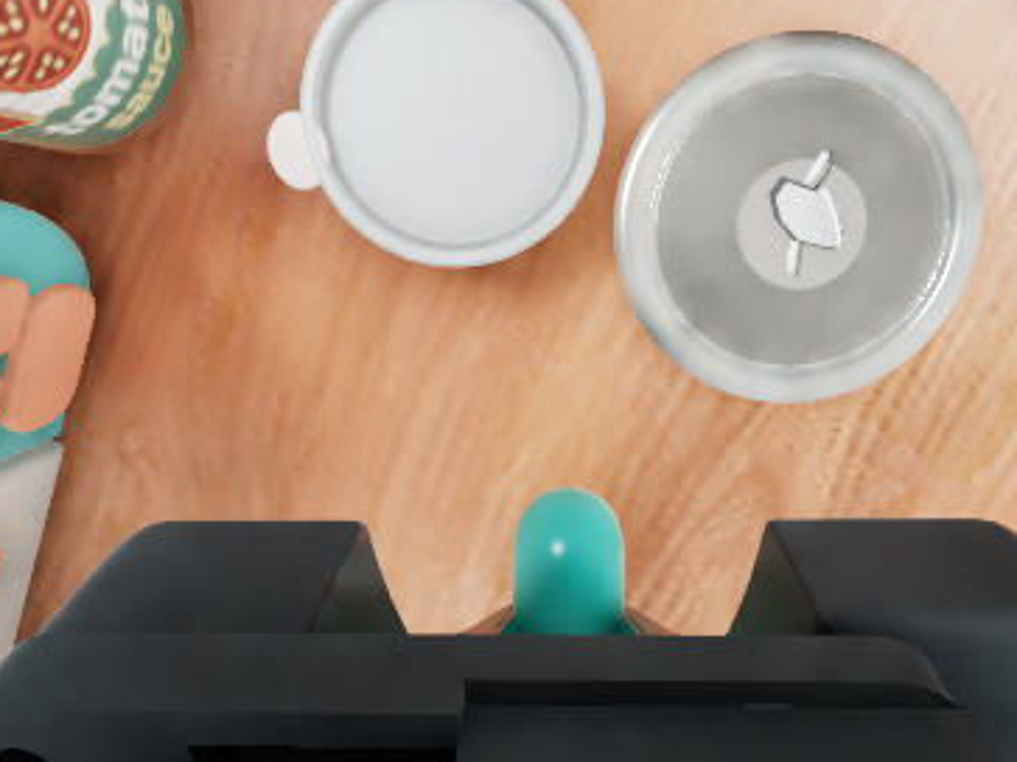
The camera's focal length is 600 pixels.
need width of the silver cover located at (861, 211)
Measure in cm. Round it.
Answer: About 10 centimetres.
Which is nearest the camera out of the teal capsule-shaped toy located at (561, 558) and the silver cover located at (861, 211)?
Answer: The teal capsule-shaped toy.
